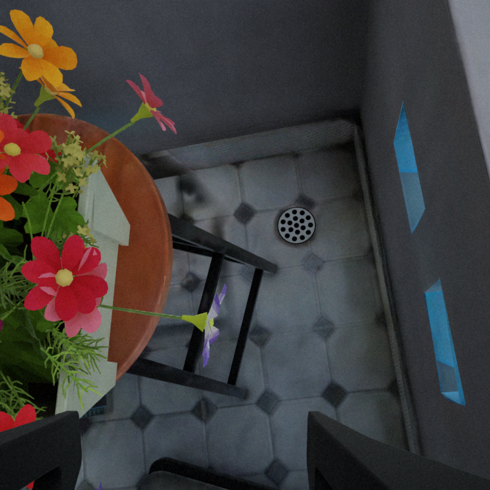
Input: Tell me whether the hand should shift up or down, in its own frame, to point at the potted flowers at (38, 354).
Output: down
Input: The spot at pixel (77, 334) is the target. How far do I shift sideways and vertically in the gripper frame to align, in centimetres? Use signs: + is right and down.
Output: [-7.7, 3.8]
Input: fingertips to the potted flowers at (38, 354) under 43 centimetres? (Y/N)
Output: Y
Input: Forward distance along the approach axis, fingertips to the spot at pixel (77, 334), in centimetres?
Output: 15.6
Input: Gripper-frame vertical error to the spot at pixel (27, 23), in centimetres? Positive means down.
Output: -11.4
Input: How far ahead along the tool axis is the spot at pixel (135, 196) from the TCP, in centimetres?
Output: 39.0
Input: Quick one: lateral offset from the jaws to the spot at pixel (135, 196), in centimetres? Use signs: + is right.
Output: -8.9
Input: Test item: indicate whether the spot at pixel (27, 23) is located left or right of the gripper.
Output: left
